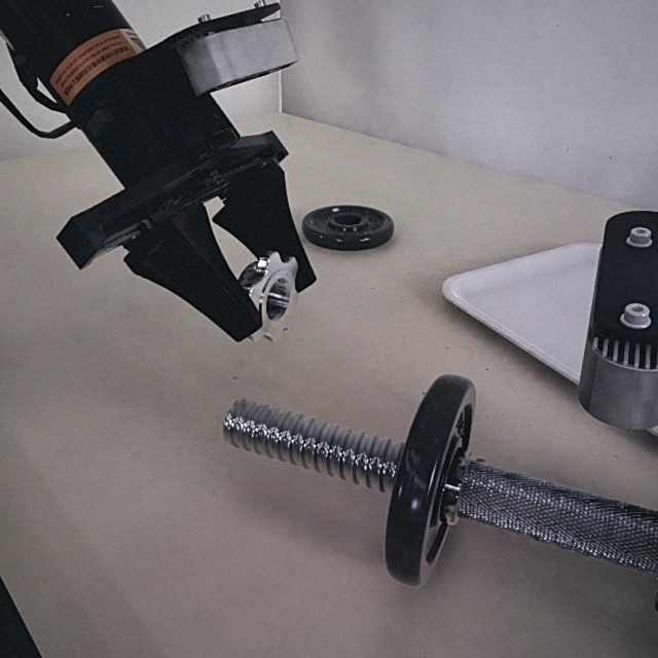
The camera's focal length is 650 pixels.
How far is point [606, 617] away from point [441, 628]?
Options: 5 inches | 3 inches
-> 3 inches
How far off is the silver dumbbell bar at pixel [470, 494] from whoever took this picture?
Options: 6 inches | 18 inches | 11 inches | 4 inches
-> 11 inches
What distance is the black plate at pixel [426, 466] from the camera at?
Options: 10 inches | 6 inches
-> 10 inches
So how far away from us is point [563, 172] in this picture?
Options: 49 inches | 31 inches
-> 31 inches
